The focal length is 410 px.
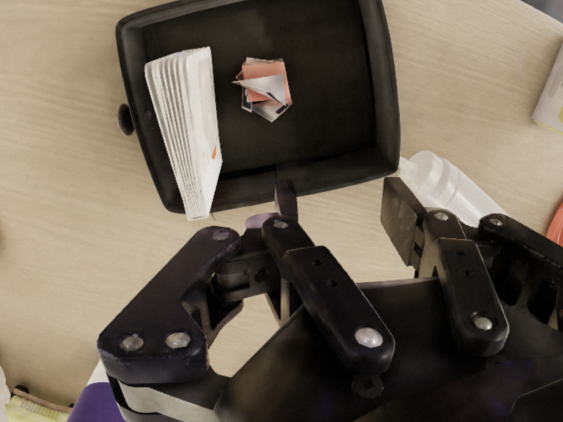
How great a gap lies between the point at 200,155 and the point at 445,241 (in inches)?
5.90

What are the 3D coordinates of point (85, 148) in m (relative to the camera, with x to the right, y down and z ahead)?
(-0.166, -0.051, 0.318)

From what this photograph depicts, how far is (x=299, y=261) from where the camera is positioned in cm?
10.0

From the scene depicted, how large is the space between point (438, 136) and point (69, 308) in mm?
401

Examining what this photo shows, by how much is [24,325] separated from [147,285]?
422 millimetres

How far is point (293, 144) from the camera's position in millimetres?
315

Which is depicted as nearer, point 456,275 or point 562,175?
point 456,275

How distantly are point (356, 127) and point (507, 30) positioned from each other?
16.1 centimetres

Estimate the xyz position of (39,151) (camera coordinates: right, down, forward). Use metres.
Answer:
(-0.213, -0.050, 0.316)

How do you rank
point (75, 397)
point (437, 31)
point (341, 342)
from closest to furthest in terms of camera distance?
point (341, 342) → point (437, 31) → point (75, 397)

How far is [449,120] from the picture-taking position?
1.059 feet

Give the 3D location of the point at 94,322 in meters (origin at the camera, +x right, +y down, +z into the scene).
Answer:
(-0.199, 0.122, 0.400)

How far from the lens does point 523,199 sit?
361mm

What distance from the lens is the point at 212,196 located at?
251 millimetres

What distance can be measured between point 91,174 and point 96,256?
8.5 cm

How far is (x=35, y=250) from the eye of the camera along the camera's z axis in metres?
0.359

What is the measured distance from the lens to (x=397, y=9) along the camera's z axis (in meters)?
0.282

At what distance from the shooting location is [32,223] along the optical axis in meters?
0.346

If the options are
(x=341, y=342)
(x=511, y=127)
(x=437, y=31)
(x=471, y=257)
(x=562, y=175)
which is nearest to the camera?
(x=341, y=342)

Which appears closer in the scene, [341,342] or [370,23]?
[341,342]

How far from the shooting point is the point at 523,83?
310 millimetres

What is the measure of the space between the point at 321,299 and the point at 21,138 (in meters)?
0.336

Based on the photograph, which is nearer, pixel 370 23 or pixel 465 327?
pixel 465 327
